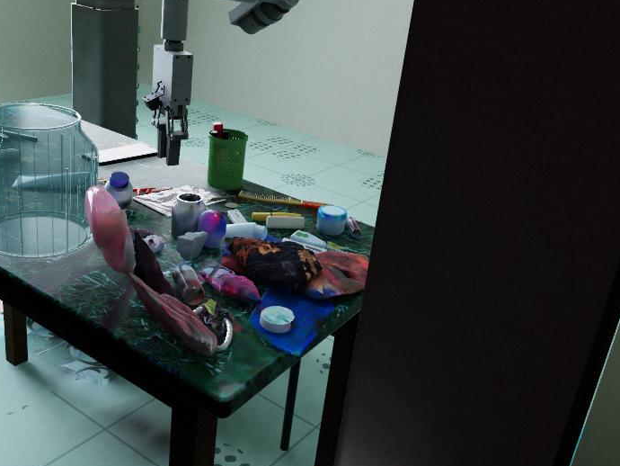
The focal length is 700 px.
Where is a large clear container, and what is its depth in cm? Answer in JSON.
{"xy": [11, 195], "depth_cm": 104.1}
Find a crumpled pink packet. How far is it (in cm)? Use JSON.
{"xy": [225, 284], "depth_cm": 102.9}
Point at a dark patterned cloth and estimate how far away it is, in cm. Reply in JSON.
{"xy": [286, 259], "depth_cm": 108.8}
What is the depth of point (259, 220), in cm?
131.5
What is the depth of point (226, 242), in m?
1.218
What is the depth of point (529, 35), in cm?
42.8
